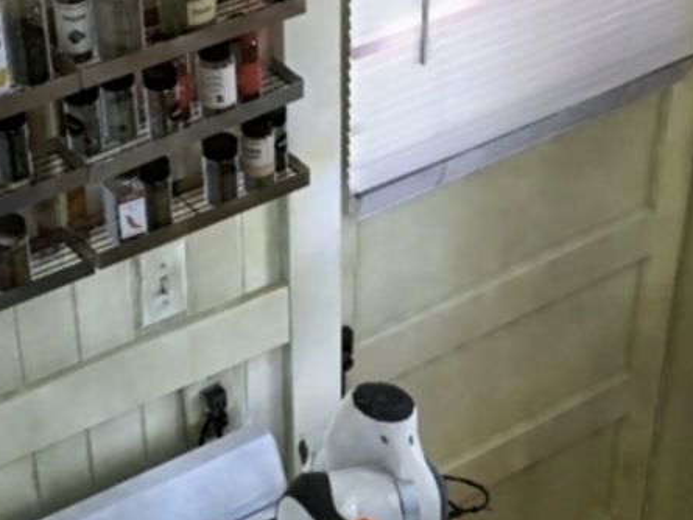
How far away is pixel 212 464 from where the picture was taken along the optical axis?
2.531 metres

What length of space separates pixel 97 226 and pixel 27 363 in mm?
208

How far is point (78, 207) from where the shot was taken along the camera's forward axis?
2.287m

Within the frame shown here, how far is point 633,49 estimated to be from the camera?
291.3 cm

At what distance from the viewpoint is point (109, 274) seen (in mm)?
2377

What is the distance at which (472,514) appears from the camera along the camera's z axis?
11.081 feet

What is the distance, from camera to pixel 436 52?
2.658 m

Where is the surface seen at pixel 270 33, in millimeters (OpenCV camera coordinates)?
(-95, -284, 2337)

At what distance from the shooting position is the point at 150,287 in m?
2.423

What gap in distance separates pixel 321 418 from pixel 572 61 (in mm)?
671

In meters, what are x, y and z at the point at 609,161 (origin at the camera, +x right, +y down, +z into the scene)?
(0.442, -0.166, 3.096)

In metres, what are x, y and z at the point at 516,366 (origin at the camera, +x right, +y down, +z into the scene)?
(0.298, 0.187, 3.229)

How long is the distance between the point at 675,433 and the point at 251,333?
1281 millimetres

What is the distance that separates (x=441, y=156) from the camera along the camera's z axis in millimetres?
2775

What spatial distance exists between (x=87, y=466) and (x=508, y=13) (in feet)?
2.917

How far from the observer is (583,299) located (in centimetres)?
325.0
